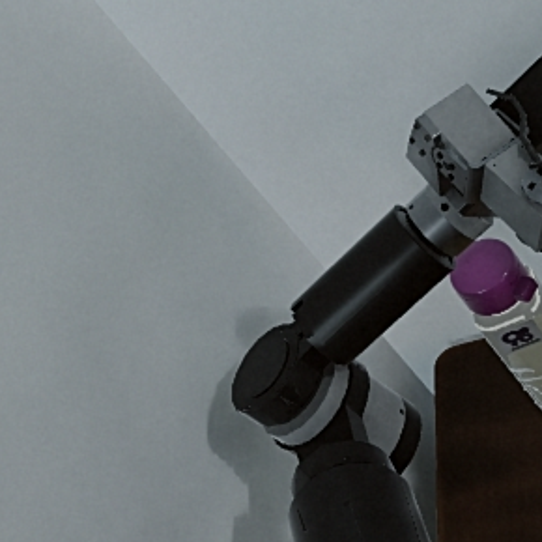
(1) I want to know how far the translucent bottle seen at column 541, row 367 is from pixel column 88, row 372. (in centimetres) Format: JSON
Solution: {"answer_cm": 36.7}
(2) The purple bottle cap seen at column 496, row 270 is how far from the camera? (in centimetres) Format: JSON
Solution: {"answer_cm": 95.5}
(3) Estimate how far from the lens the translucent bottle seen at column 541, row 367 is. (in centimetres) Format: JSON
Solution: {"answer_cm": 101.6}
